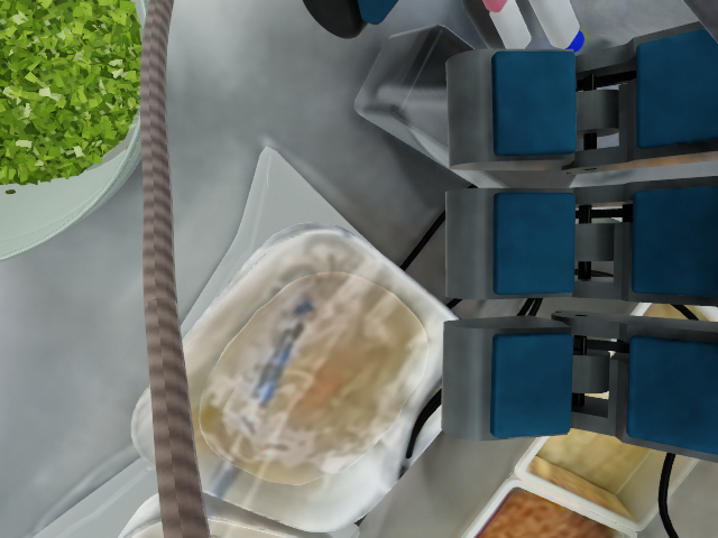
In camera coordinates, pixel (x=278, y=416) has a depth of 25.0cm.
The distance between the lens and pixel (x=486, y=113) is 10.9cm.
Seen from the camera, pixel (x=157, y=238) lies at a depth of 6.1cm.
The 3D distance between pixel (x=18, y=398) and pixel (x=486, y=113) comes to 27.2cm.
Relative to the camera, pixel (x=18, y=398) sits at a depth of 25.8cm.
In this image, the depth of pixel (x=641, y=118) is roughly 10.6cm.
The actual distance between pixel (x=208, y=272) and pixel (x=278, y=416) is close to 8.4cm.
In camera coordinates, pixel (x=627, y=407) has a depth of 10.7cm.
